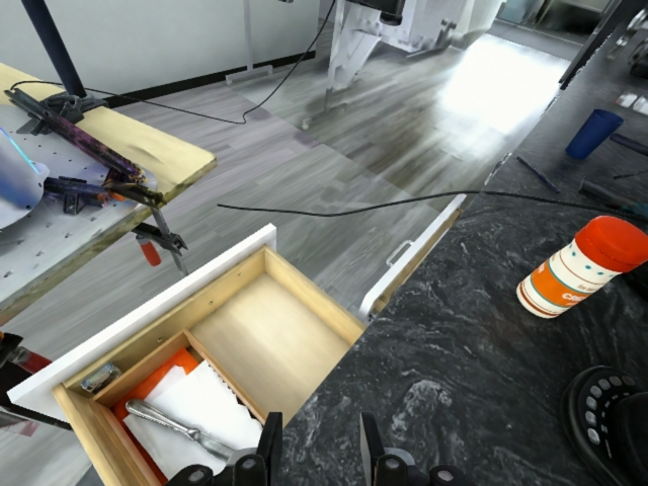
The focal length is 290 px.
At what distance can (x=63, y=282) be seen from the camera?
1316 millimetres

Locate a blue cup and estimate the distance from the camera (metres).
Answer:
[604,128], 0.792 metres

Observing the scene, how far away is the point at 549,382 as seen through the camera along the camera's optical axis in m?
0.413

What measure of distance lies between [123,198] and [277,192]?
1436 mm

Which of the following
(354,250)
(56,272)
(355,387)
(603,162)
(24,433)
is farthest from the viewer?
(354,250)

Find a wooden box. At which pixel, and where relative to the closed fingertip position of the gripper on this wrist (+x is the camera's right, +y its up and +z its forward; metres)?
(135,464), offset (-0.235, -0.175, 0.206)

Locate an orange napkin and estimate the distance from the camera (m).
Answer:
(179, 361), 0.497 m

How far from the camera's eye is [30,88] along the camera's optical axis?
2.242 ft

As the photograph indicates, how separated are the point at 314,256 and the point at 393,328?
1.176 metres

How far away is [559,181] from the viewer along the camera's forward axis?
0.774 m

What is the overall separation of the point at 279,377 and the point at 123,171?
0.441m

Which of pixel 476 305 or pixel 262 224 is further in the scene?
pixel 262 224

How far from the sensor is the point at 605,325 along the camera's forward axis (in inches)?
19.29

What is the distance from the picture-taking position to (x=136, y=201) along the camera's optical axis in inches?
18.87

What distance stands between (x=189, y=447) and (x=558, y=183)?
0.985m

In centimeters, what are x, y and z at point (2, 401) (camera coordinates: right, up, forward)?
(-50.7, -25.0, 46.2)

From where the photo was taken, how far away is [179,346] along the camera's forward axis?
19.47 inches

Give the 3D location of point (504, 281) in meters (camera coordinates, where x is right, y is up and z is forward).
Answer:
(0.322, -0.070, 0.523)

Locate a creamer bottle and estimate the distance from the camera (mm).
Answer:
[562,285], 426 mm

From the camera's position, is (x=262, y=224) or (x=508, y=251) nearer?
(x=508, y=251)

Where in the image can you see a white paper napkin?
(201, 400)

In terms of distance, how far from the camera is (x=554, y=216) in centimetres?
67.1
